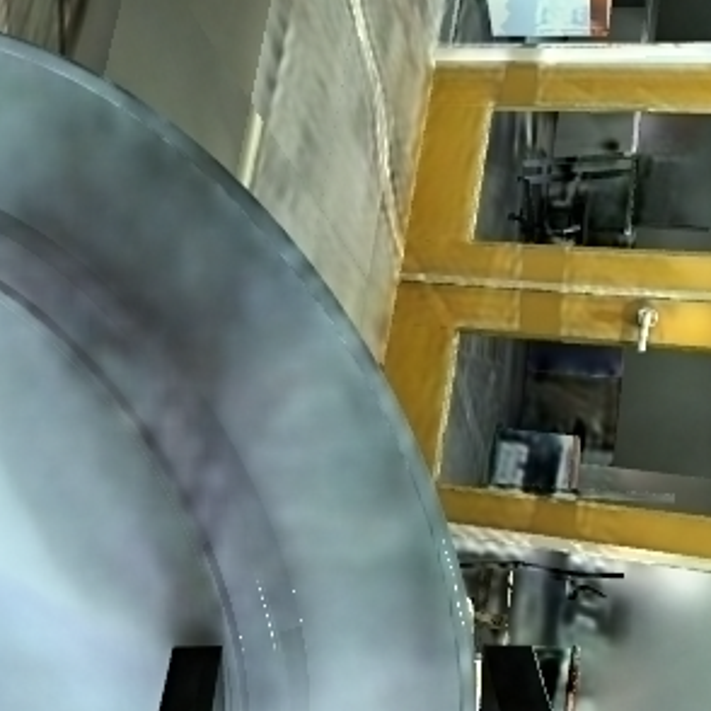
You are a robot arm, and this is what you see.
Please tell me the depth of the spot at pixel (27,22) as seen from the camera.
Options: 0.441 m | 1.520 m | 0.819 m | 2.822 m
1.520 m
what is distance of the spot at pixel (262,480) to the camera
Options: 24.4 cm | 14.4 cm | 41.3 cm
14.4 cm
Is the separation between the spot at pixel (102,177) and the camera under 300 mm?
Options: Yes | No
Yes
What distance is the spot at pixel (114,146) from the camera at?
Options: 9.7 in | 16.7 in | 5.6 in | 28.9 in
5.6 in
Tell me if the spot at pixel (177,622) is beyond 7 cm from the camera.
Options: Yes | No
Yes
